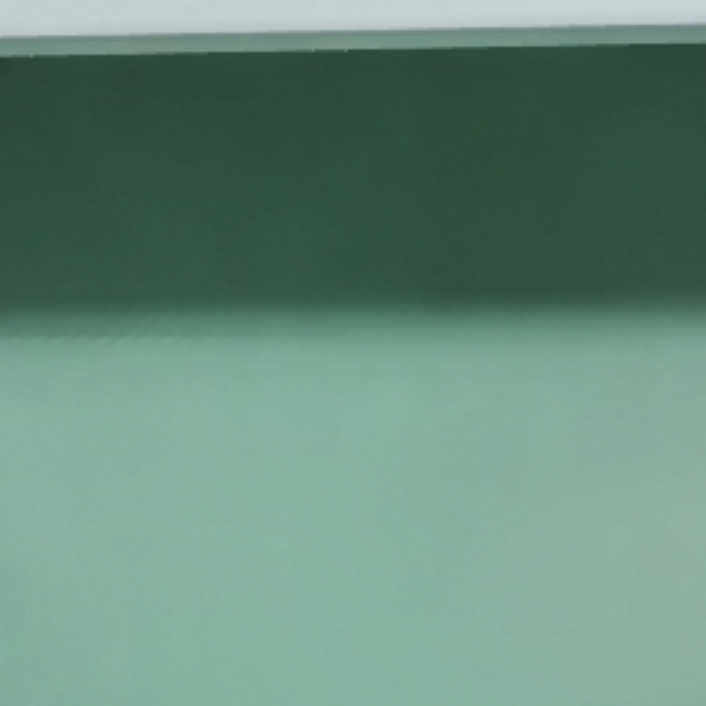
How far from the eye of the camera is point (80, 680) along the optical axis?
3.599 feet

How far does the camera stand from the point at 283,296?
43.00 inches

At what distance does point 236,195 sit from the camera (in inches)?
42.84

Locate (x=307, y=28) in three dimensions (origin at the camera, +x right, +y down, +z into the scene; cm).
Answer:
(-0.9, -6.7, 43.1)

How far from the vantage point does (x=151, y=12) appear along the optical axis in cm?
42.8

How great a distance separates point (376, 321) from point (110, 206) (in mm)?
151

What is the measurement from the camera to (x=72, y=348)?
3.568ft

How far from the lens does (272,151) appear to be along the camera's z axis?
108.8 centimetres

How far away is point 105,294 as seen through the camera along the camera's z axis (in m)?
1.087

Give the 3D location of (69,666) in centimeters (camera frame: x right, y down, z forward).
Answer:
(-15.0, 16.6, 109.6)

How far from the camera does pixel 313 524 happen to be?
109.9cm

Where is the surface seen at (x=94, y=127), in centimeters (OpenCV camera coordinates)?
(-13.5, -11.8, 108.2)

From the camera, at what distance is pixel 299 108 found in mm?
1088
